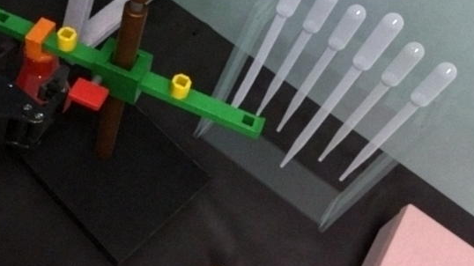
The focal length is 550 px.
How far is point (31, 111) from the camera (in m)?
0.37
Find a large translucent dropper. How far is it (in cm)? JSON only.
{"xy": [373, 42], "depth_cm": 37.9}
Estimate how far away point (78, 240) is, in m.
0.47
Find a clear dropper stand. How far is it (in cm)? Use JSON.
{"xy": [298, 192], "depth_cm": 52.9}
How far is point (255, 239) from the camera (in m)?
0.50
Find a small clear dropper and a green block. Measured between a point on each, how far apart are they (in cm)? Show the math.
Small clear dropper: at (319, 13), depth ≈ 39.5 cm
Green block: at (123, 83), depth ≈ 39.8 cm
Difference across the image ≈ 15.0 cm
Depth difference = 39.8 − 39.5 = 0.3 cm
Distance = √(difference across the image² + depth difference²) = √(15.0² + 0.3²) = 15.0 cm
